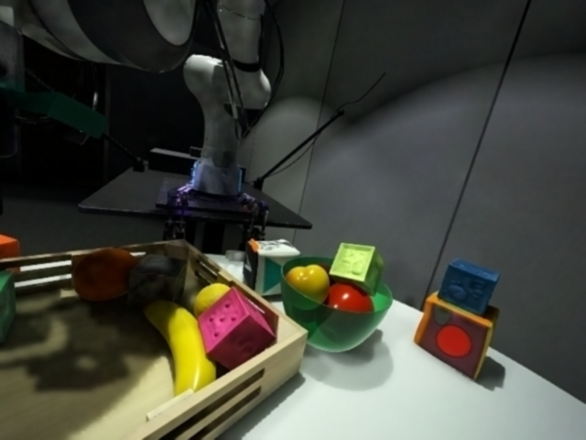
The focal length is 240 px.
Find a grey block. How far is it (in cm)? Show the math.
Position in the image: (164, 270)
Endpoints: (129, 279), (184, 287)
Size in the image = √((184 - 129)² + (287 - 279)²) = 56 px
True size ≈ 7.9 cm
Distance from the camera = focal length × true size / size in the image = 240 × 7.9 / 56 = 33.9 cm
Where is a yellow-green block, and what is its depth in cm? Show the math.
Position in the image: (369, 265)
Endpoints: (335, 256), (381, 275)
Size in the image = √((381 - 335)² + (275 - 256)²) = 50 px
True size ≈ 7.5 cm
Distance from the camera = focal length × true size / size in the image = 240 × 7.5 / 50 = 36.0 cm
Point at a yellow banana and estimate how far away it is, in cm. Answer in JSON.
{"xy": [179, 335], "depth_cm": 25.2}
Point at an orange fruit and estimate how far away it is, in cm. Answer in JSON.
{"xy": [104, 282], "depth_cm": 29.8}
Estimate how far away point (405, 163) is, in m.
1.405
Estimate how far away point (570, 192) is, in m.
0.882
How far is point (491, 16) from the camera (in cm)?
109.6
